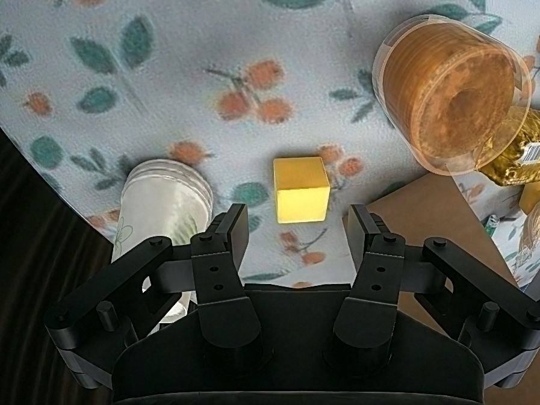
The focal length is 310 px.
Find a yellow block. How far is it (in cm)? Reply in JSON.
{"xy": [299, 191], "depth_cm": 20.0}
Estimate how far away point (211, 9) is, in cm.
15.2
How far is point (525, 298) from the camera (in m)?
0.065
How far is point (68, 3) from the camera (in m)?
0.126
